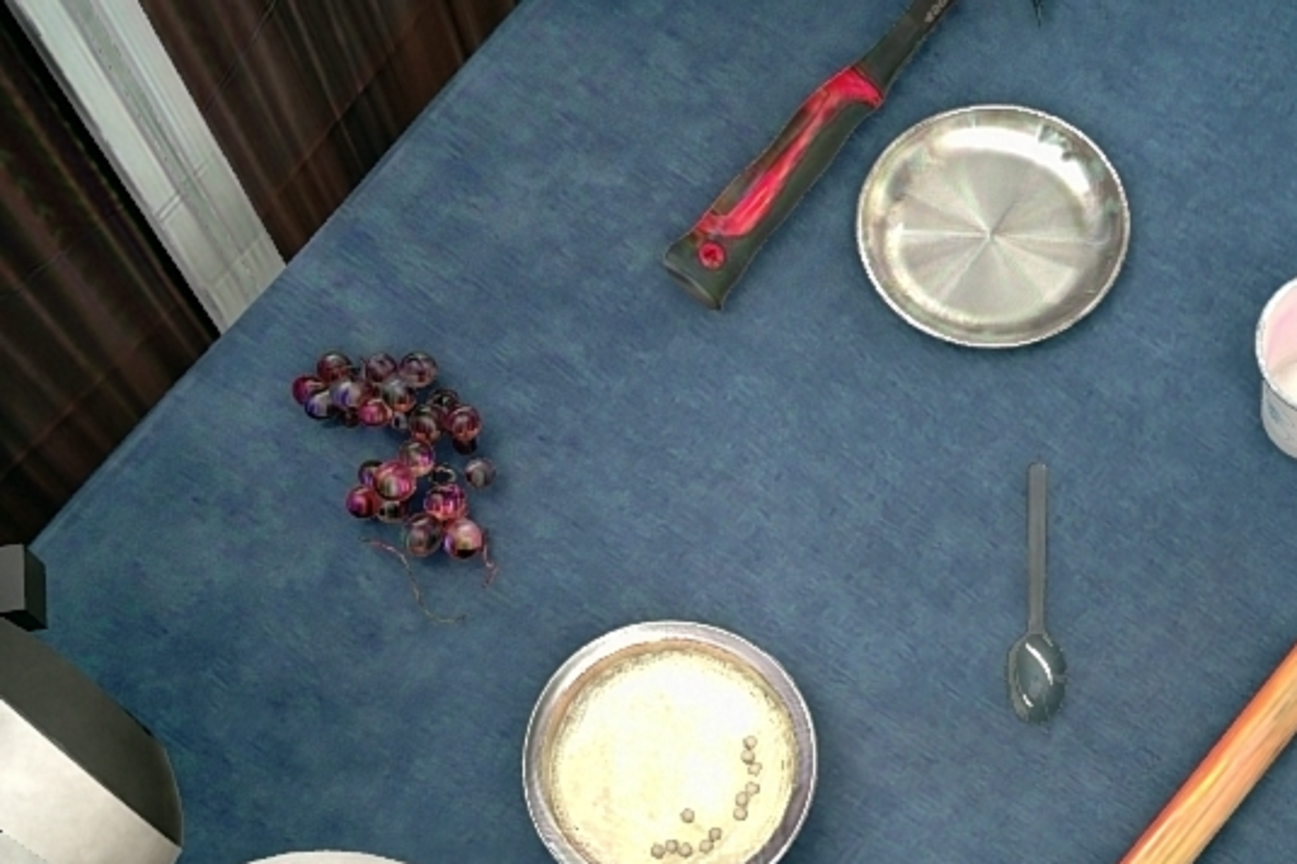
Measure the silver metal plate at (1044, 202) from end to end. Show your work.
Physical size ≈ 13.9 cm
Edge pixels: (856, 226), (1130, 226)
Apparent size = 1130 − 856 = 274 px
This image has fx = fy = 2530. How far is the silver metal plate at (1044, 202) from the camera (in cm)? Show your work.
Depth = focal length × physical size ÷ apparent size = 2530 × 13.9 ÷ 274 = 128.3 cm
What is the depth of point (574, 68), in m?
1.351
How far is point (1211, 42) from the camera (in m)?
1.335
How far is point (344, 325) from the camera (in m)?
1.305
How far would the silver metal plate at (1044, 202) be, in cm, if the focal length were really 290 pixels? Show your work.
Depth = focal length × physical size ÷ apparent size = 290 × 13.9 ÷ 274 = 14.7 cm
